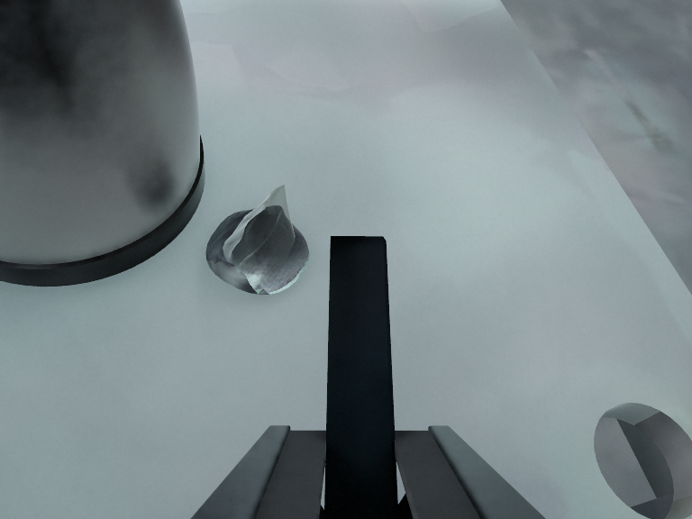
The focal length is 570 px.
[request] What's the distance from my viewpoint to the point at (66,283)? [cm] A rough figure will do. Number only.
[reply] 30
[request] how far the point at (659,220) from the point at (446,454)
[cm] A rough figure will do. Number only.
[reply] 163
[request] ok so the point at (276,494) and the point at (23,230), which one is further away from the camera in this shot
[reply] point at (23,230)
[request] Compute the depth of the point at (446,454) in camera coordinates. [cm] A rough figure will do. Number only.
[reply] 9
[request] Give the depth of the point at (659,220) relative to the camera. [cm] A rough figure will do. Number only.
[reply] 150
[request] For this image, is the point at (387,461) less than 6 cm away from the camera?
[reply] No
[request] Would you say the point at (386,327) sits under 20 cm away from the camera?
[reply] Yes
